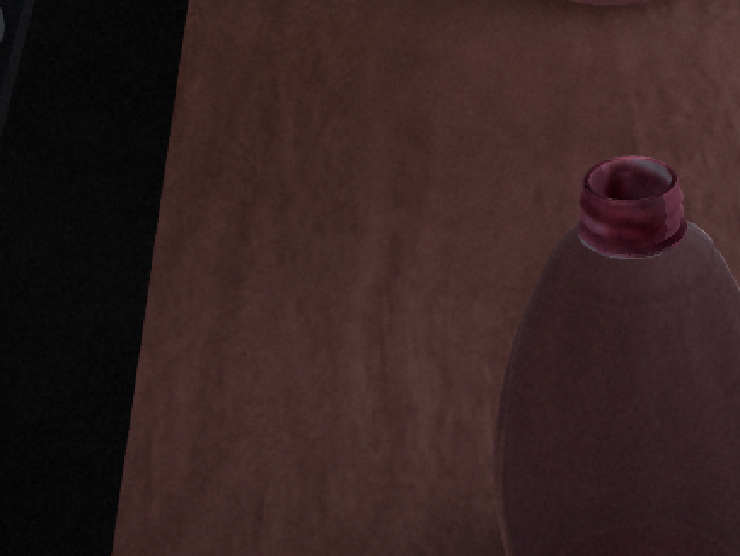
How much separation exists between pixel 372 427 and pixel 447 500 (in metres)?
0.047

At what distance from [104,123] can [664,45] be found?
1.598 meters

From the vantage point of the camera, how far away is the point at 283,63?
3.578 ft

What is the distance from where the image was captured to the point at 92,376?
7.422 ft

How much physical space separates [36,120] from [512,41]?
5.264 ft

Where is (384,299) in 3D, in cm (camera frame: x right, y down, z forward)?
(0.5, 0.7, 93.7)

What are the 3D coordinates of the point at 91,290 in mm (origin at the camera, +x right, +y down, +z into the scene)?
(-240, 11, 2376)

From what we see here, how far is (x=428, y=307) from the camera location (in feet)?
3.051

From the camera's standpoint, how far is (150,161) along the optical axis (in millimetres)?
2562

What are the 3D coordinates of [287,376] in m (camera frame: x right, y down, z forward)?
(-0.027, 0.032, 0.902)

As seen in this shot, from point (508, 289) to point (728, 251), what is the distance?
7.7cm

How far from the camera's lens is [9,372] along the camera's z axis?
2277 millimetres

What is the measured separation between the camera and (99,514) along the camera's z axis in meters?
2.100

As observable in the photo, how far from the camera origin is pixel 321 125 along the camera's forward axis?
3.429 ft

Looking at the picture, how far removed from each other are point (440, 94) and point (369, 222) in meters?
0.096

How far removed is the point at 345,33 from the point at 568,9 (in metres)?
0.091

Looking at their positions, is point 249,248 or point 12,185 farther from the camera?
point 12,185

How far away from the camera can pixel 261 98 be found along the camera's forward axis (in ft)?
3.503

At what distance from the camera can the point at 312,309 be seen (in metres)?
0.935
